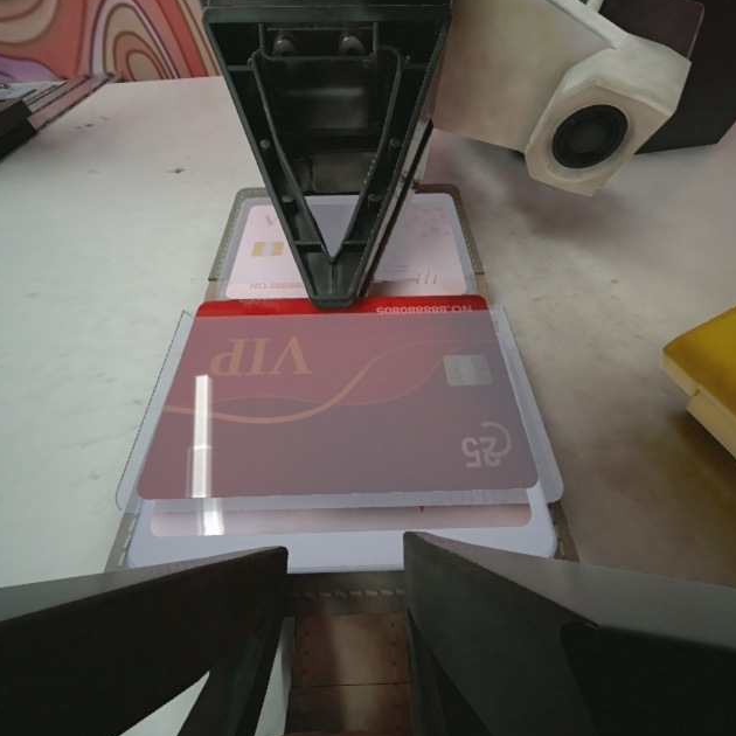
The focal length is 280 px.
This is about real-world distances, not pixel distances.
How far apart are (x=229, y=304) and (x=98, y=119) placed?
1.146ft

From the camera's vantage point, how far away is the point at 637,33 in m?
0.083

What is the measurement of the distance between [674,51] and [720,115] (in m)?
0.191

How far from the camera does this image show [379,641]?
0.181 feet

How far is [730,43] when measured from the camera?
15.2cm

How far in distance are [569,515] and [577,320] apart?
73 millimetres

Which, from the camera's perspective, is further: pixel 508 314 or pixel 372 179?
pixel 508 314

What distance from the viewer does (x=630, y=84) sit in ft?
0.256

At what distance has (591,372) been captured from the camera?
93 mm

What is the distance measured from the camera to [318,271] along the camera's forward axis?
81 millimetres

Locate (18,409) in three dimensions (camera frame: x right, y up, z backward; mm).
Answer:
(-111, -13, -88)

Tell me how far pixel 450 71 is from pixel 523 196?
0.277 ft

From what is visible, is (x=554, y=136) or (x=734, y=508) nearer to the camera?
(x=734, y=508)

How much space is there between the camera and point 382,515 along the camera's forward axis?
6.2cm

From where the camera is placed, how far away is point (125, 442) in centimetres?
8.2

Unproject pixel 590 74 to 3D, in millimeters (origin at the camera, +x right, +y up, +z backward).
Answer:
(65, 85, -80)

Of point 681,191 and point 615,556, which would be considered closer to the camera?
point 615,556
